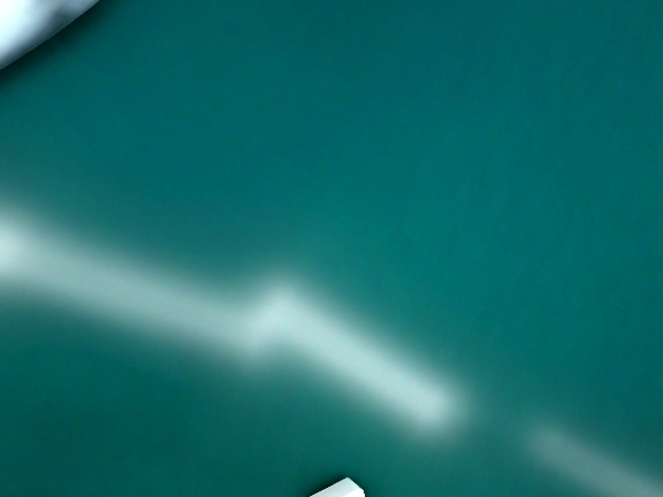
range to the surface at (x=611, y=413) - 0.271 metres
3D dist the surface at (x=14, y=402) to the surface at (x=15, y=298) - 0.031 metres
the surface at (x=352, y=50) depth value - 0.228 metres
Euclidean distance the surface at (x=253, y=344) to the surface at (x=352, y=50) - 0.110 metres
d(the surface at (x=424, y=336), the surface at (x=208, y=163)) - 0.101 metres
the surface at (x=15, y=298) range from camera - 0.187 metres
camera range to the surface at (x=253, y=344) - 0.214 metres
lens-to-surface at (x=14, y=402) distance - 0.186 metres
